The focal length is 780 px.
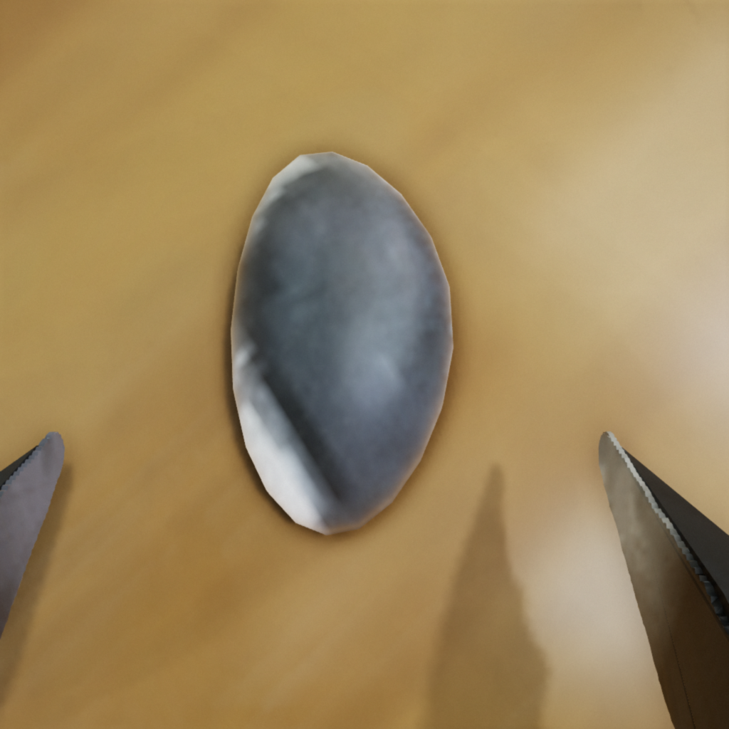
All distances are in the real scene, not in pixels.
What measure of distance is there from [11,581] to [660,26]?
0.158 metres

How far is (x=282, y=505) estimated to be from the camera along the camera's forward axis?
0.424 feet

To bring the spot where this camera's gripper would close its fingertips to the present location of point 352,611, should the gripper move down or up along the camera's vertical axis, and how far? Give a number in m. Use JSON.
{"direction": "down", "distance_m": 0.032}

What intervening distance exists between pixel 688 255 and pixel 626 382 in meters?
0.029

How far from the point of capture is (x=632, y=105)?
0.518ft

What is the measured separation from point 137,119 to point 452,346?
0.081 m

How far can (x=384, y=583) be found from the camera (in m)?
0.133

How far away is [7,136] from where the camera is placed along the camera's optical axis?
15.8cm

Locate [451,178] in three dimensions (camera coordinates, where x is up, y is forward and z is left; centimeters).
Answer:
(3.7, 15.4, -1.7)

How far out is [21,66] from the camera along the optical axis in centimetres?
16.3

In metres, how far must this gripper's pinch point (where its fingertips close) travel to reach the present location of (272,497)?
0.032

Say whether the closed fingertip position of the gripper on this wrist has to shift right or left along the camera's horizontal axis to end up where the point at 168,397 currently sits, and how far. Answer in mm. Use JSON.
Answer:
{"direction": "left", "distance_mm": 31}

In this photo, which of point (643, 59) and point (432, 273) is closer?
point (432, 273)

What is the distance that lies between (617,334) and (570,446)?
2.3 cm

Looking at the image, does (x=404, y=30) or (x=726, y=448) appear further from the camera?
(x=404, y=30)

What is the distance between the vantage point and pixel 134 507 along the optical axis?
137 millimetres

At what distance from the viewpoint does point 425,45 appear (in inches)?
6.40

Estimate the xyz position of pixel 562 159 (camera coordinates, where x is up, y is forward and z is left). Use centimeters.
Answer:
(4.1, 15.5, -3.9)

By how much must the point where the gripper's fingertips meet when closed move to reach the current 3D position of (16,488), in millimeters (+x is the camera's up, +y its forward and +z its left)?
(-5, -16, 37)

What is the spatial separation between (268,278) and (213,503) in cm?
4.2

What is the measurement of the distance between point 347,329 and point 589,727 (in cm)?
7.6

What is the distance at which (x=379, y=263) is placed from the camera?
0.123m

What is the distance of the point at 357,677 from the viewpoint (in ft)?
0.423

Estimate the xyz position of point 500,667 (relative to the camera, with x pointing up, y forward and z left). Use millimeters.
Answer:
(-50, 129, -22)
